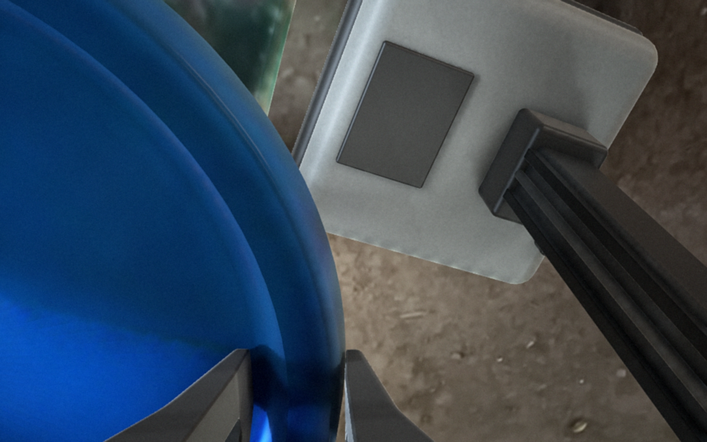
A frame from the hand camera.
What's the depth to point (560, 114)? Tell me briefly.
Answer:
Around 1031 mm.
How much extra depth does point (559, 238) have over point (92, 34)? Answer in a sentence.
Answer:
I'd say 746 mm.
Distance of point (391, 76) from the lens? Answer in a sentence.
Answer:
Its depth is about 959 mm.
